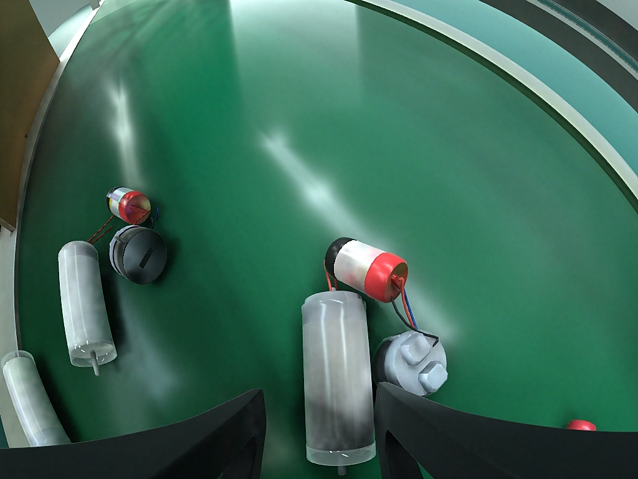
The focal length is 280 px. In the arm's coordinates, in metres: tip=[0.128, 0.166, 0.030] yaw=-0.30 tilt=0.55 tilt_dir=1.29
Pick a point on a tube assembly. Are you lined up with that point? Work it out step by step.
Tube assembly: pixel (81, 316)
Going straight down, the gripper lands at: (319, 402)
Offset right in the image: about -0.088 m
Offset up in the image: about 0.019 m
Image right, in the arm's axes = (cos(yaw), sin(yaw)) = (cos(-0.30), sin(-0.30)) = (0.955, -0.296)
Image up, in the arm's axes = (-sin(yaw), cos(yaw)) = (0.296, 0.955)
Move = offset right * image right + offset up * image up = -0.088 * (0.955, -0.296) + 0.019 * (0.296, 0.955) = (-0.078, 0.044) m
Goal = tip + move = (0.128, 0.166) + (-0.078, 0.044) = (0.050, 0.210) m
Length of the move = sqrt((-0.078)^2 + 0.044^2) = 0.090 m
Lined up (within 0.02 m)? 0.090 >= 0.02, so no
